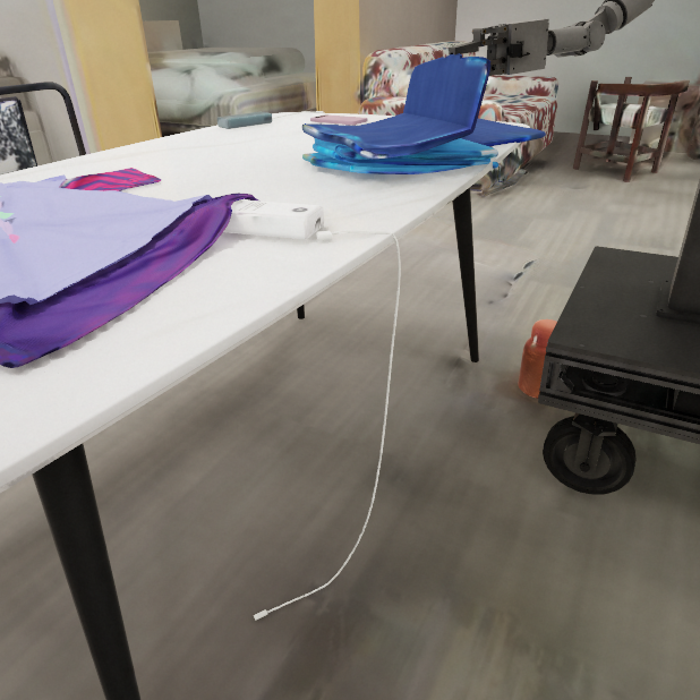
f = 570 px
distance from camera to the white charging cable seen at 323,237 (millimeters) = 737
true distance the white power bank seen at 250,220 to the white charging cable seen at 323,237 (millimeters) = 102
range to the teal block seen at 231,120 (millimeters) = 1549
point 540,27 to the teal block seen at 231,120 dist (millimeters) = 826
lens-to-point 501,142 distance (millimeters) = 1253
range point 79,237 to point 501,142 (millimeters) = 914
